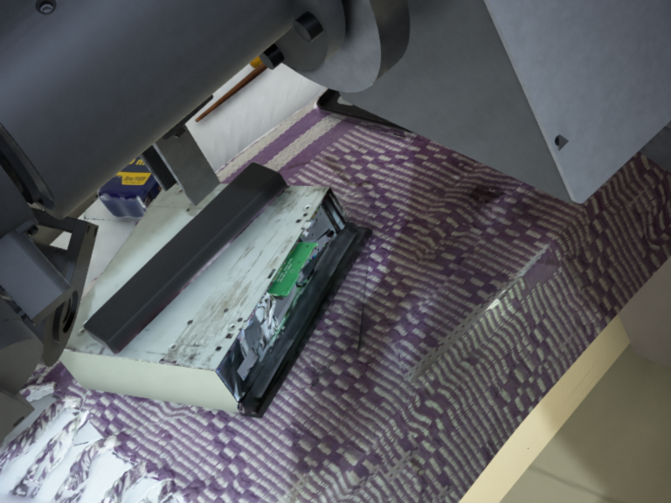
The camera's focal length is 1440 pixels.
Estimate how far from the lens point (386, 361) is. No need to be exact. Reply in plain English.
96 centimetres or so.
how far away is the brown handled thin brush at (256, 73) from the camera in this shot
No need to be exact. Reply in plain English.
Depth: 130 centimetres.
So how far away from us is point (373, 316) in this picture? No need to be exact. Reply in plain English.
About 100 centimetres from the camera.
What's the distance between the brown handled thin brush at (256, 73) and point (246, 360)? No need to be exact. Reply in plain English.
They're about 38 centimetres apart.
Depth reading at point (162, 423)? No need to be exact. Reply in plain English.
It's roughly 101 centimetres from the lens.
Does point (29, 125) appear deeper in the image than point (391, 314)? True or false?
False.
From this vantage point, how far off is point (316, 217)? No need to be exact. Reply in plain English.
It's about 104 centimetres away.
From the camera, how far is point (246, 360)? No need to be exact. Reply in plain English.
Its depth is about 100 centimetres.
